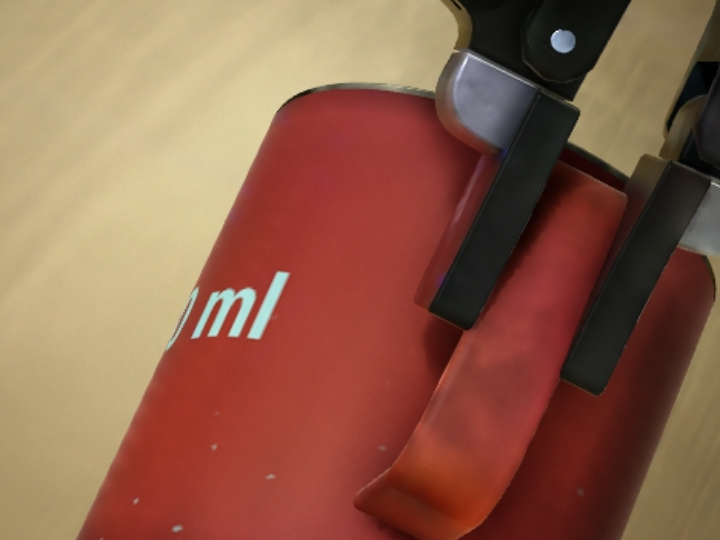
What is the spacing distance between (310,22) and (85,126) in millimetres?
87

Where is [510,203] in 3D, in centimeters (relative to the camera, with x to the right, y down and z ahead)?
(2.2, -1.0, 42.4)

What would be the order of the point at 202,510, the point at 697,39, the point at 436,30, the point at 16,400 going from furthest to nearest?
the point at 697,39 > the point at 436,30 > the point at 16,400 > the point at 202,510

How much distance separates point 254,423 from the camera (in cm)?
45.3

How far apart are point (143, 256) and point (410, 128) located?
0.178m

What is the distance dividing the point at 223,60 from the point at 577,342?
286mm

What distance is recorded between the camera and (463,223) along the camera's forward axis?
0.431 meters

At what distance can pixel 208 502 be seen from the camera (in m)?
0.448

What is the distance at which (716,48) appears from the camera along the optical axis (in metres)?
0.436

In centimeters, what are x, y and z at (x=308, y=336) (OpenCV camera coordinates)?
(-0.8, 1.1, 45.7)

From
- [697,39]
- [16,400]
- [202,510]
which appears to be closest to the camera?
[202,510]

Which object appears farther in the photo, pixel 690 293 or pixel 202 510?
pixel 690 293

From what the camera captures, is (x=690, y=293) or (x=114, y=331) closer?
(x=690, y=293)

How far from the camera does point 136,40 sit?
689 mm

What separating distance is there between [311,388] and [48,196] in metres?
0.199

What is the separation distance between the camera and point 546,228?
0.433 metres

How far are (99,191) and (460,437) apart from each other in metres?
0.240

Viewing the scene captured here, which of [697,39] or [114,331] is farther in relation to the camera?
[697,39]

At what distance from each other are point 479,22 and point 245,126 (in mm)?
264

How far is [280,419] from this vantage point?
1.481 feet

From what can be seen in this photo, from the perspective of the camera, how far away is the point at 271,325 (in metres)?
0.462

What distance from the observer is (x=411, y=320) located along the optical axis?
456 mm

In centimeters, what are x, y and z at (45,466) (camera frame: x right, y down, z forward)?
(-6.4, 4.0, 58.3)
